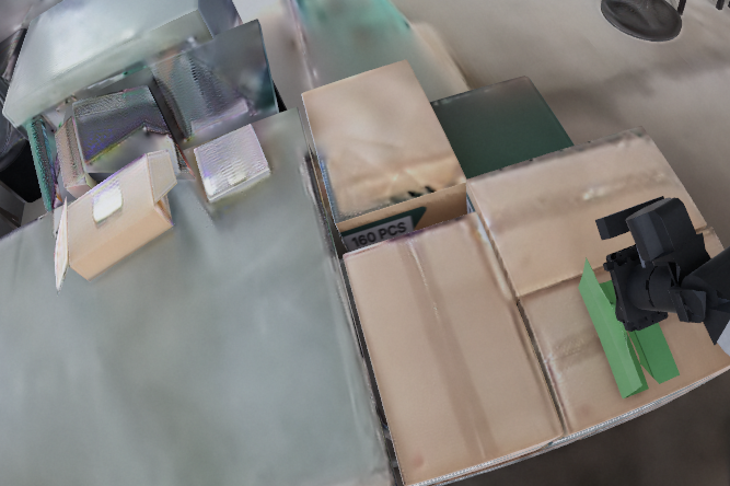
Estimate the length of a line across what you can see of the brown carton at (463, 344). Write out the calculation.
True span ≈ 27.5 cm
Endpoints: (374, 373), (525, 325)
Span in the image = sqrt((525 - 374)^2 + (373 - 325)^2) = 158 px
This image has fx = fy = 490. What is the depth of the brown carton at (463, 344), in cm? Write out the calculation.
Depth = focal length * true span / span in the image = 490 * 27.5 / 158 = 85.3 cm
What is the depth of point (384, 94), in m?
1.127
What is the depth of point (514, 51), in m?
2.095
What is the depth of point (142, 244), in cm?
107.8
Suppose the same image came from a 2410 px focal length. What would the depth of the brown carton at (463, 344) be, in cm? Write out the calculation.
Depth = focal length * true span / span in the image = 2410 * 27.5 / 158 = 419.5 cm
